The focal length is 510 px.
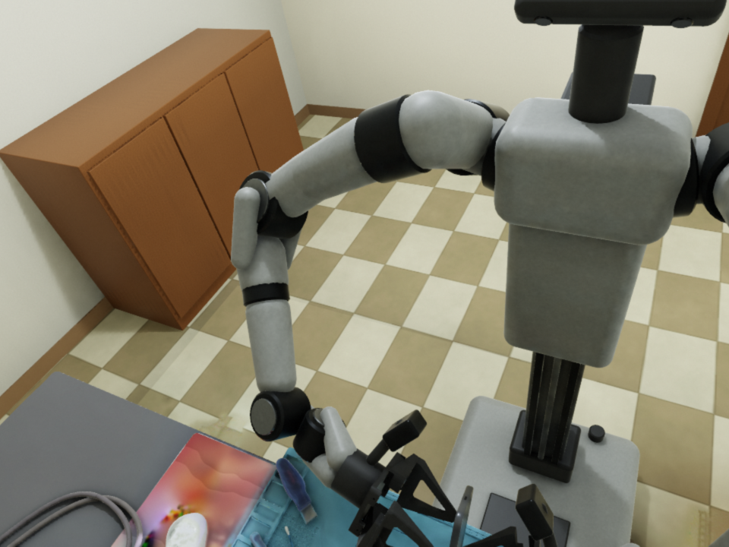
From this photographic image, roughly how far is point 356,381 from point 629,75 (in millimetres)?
1508

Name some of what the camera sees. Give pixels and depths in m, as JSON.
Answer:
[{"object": "grey phone", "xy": [458, 525], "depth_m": 0.546}, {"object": "blue handled pry knife", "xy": [300, 496], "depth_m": 0.803}]

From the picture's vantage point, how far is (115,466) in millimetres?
925

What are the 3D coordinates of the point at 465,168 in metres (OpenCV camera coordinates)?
(0.126, -0.131, 0.638)

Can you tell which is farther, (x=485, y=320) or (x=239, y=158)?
(x=239, y=158)

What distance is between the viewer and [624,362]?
1740mm

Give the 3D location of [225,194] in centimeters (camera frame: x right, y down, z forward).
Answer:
(-59.3, -34.1, 222.5)

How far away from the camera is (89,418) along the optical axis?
1008mm

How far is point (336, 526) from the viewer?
0.780 meters

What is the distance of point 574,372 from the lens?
99.2 cm

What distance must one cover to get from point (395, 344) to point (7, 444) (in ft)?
4.092

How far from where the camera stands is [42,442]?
3.239ft

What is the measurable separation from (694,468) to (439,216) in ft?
4.695

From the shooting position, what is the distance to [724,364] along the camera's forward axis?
167.4 centimetres

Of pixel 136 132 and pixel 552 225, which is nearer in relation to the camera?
pixel 552 225

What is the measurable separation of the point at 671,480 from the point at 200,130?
6.534ft

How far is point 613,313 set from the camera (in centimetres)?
69.4

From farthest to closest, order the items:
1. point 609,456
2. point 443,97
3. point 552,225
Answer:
1. point 609,456
2. point 552,225
3. point 443,97
